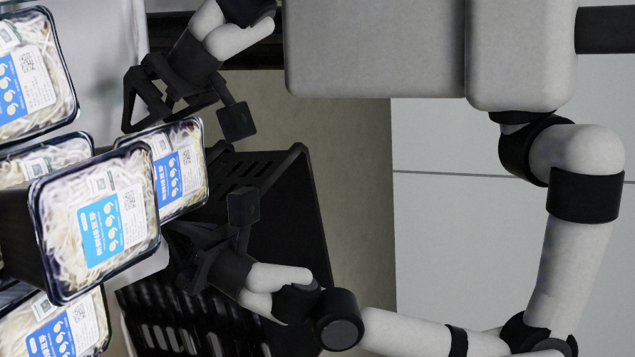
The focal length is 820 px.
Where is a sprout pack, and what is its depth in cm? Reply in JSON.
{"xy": [60, 253], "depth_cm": 74.3}
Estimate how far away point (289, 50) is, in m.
1.197
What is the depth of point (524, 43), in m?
1.018
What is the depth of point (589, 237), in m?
1.008
